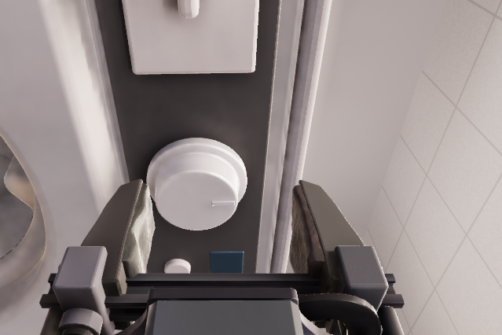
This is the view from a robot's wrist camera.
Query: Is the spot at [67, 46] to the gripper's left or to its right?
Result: The spot at [67, 46]? left.
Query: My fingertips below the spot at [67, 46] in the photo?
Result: Yes.
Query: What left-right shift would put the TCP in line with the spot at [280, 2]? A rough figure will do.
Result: Close to 2 centimeters to the right.
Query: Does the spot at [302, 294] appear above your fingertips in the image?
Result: No.
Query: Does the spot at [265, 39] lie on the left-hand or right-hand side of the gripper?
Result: Right for the spot at [265, 39].
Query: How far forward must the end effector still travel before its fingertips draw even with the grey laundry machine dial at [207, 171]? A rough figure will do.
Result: Roughly 3 centimeters.
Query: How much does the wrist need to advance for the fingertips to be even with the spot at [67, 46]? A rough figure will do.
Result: Roughly 4 centimeters ahead of the tips.
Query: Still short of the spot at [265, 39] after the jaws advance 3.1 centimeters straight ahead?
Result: yes
